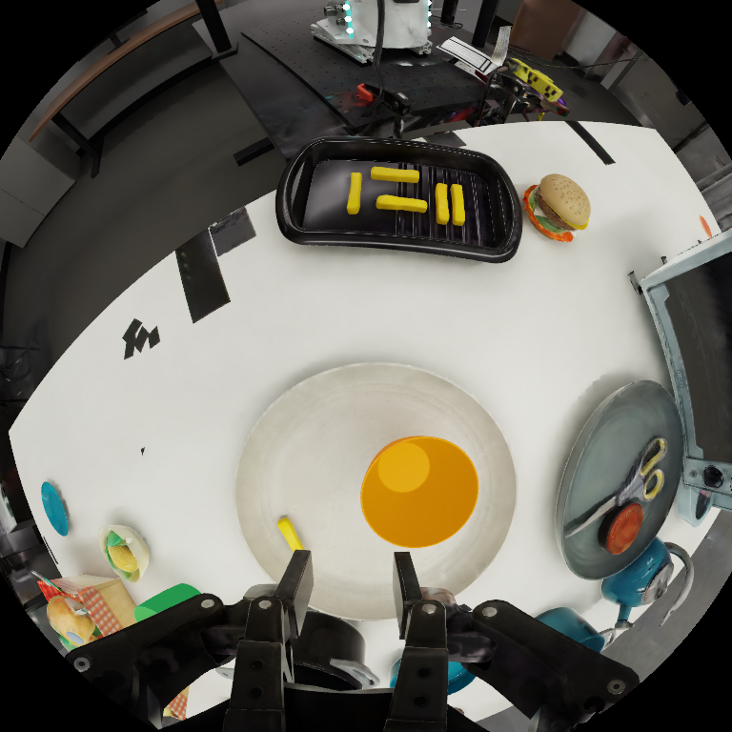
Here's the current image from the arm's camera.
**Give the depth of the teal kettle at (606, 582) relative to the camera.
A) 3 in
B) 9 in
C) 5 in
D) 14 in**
B

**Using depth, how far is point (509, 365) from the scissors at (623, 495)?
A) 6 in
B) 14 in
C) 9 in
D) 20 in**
C

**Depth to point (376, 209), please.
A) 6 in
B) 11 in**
B

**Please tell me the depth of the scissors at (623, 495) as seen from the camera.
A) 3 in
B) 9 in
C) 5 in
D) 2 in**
B

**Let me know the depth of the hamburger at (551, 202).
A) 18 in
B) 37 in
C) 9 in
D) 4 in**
C

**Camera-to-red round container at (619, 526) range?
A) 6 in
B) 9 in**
B

